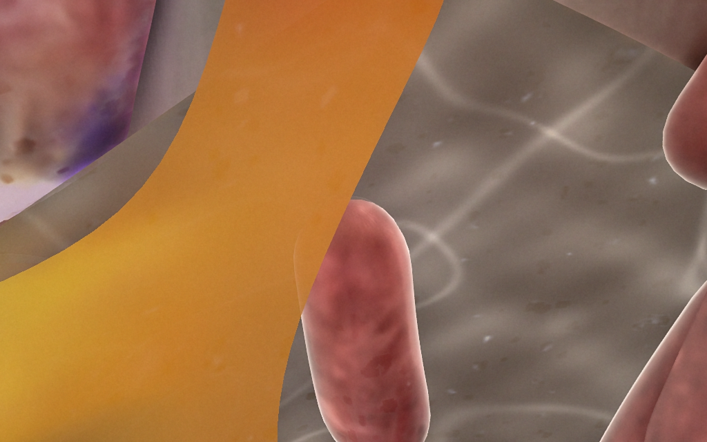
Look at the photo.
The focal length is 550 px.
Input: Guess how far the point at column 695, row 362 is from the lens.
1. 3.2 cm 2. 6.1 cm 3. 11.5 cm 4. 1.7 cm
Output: 3. 11.5 cm
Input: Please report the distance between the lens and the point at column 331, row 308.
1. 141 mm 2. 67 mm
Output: 1. 141 mm
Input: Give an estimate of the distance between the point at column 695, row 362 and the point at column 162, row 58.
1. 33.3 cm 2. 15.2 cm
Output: 2. 15.2 cm
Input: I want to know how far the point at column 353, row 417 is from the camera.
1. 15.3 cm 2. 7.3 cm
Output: 1. 15.3 cm
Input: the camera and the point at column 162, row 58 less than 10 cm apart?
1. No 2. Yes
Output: 1. No
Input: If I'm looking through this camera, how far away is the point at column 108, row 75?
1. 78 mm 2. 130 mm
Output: 2. 130 mm
